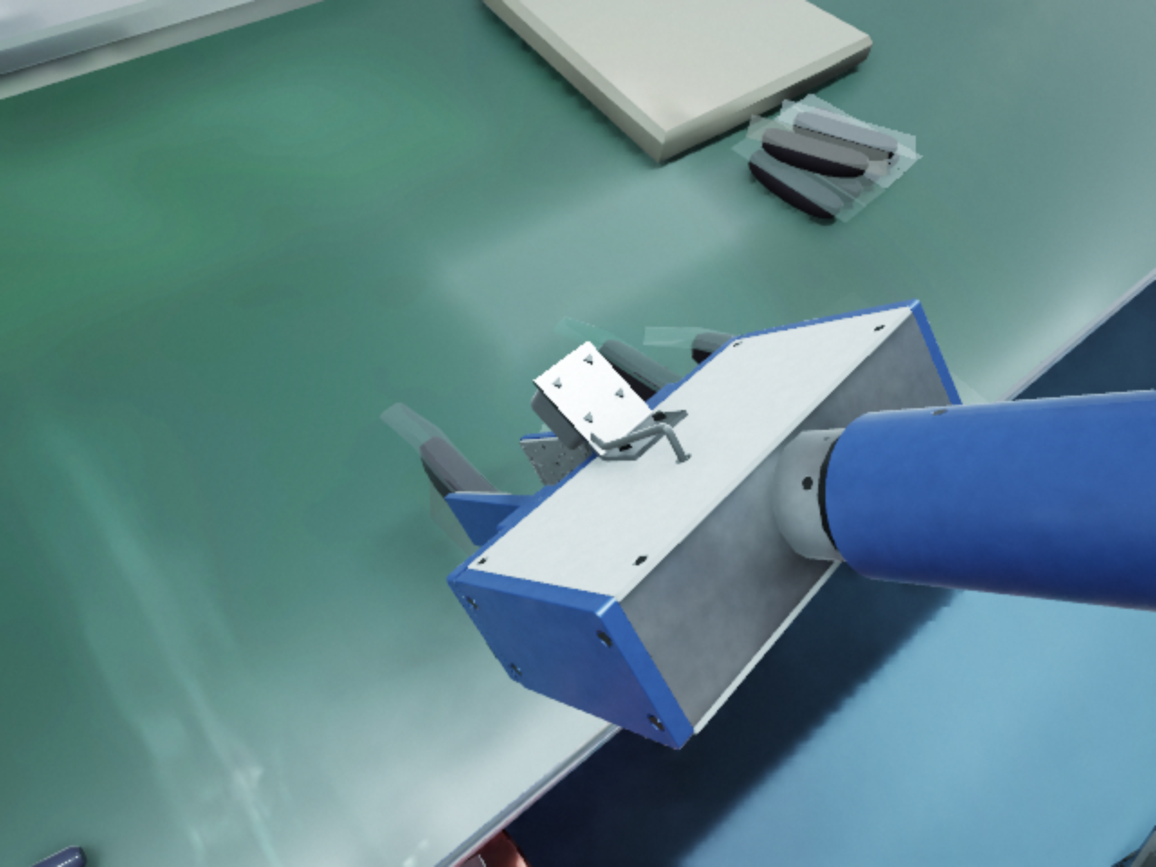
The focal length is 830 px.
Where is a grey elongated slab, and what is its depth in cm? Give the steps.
Location: (846, 125)
Opposite edges: (780, 112), (915, 150)
Apparent size = sqrt((915 - 780)^2 + (150 - 112)^2) = 140 px
Physical size ≈ 11.2 cm
Distance from the camera = focal length * physical size / apparent size = 830 * 11.2 / 140 = 66.4 cm
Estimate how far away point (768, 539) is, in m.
0.22
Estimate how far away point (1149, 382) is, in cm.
169.7
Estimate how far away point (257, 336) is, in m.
0.53
